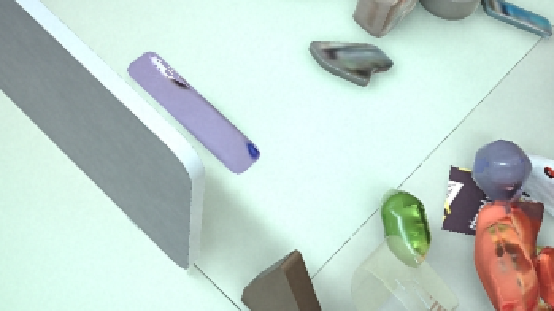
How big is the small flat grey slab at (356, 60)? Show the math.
True span ~ 11.0 cm
Opposite edges: (311, 41), (382, 72)
Apparent span = sqrt((382 - 311)**2 + (72 - 41)**2) = 77 px
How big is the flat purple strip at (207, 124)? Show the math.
True span ~ 21.7 cm
Opposite edges: (137, 58), (250, 165)
Apparent span = sqrt((250 - 137)**2 + (165 - 58)**2) = 156 px
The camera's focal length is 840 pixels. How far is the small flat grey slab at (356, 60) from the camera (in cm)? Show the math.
Distance = focal length * true span / apparent span = 840 * 11.0 / 77 = 120.0 cm
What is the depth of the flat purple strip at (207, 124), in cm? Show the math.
Distance = focal length * true span / apparent span = 840 * 21.7 / 156 = 116.8 cm
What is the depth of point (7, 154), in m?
1.05
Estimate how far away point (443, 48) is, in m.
1.24
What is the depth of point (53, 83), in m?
0.87
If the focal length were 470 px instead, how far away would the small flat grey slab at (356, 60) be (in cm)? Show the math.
Distance = focal length * true span / apparent span = 470 * 11.0 / 77 = 67.1 cm
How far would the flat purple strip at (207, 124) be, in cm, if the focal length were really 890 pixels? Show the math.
Distance = focal length * true span / apparent span = 890 * 21.7 / 156 = 123.8 cm
